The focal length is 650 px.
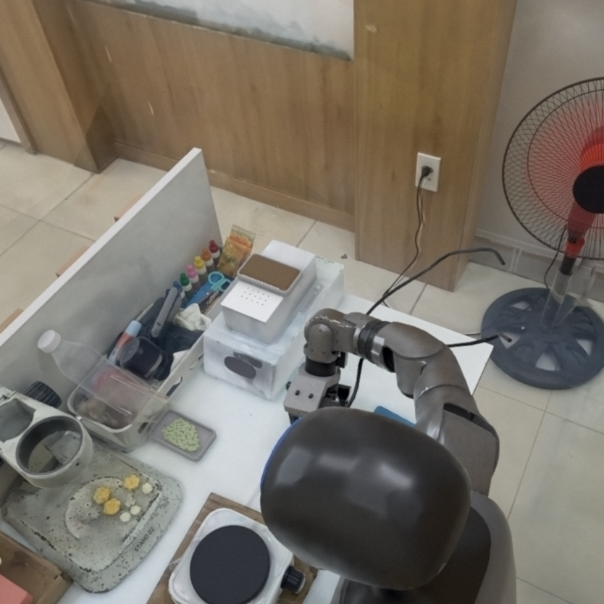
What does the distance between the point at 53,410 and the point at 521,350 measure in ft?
4.791

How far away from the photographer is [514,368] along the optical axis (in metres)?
1.915

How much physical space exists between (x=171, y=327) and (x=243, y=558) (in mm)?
418

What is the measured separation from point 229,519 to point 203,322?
0.353 m

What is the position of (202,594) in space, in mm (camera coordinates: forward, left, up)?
(837, 126, -371)

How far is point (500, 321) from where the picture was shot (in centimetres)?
202.4

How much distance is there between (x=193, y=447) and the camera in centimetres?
103.4

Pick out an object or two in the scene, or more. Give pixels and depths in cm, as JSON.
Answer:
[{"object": "white storage basket", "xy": [193, 364], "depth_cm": 111.6}, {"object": "clear plastic bottle", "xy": [80, 355], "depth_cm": 95.9}, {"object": "grey appliance", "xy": [77, 540], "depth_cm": 94.0}, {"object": "white hot plate", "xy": [234, 581], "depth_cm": 84.4}, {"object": "white box", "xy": [256, 358], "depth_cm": 104.7}]

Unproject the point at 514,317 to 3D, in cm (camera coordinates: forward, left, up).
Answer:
(202.4, -66.4, -4.9)

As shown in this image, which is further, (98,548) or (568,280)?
(568,280)

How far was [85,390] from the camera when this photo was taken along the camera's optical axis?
1.052 metres

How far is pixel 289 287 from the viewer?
3.422 ft

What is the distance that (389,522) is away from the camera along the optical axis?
0.398m

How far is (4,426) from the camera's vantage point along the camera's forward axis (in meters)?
0.884

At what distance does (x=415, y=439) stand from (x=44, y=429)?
0.595m

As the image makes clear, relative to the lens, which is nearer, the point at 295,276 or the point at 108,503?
the point at 108,503

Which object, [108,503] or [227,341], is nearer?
[108,503]

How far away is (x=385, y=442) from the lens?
0.425 m
